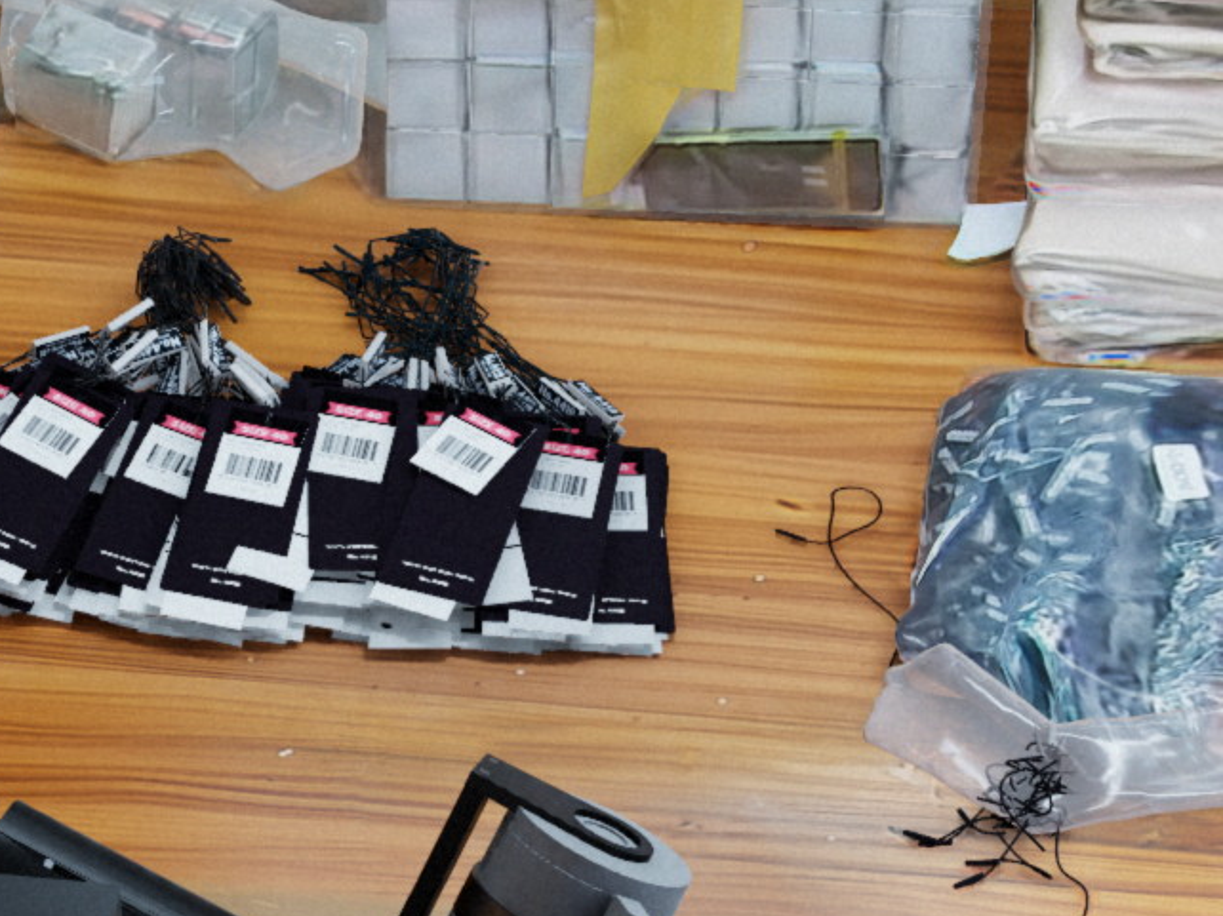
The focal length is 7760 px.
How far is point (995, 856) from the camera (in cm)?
338.1
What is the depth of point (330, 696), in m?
3.455
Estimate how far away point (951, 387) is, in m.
3.604
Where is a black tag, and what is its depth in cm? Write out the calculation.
Pixel: (456, 484)
Edges: (419, 473), (523, 500)
Size in the image = √((523 - 419)² + (500 - 473)²) = 107 px
Physical size ≈ 4.9 cm
Depth = focal length × physical size / size in the image = 7760 × 4.9 / 107 = 355.4 cm
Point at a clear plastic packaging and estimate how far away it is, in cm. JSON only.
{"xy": [132, 39], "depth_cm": 369.4}
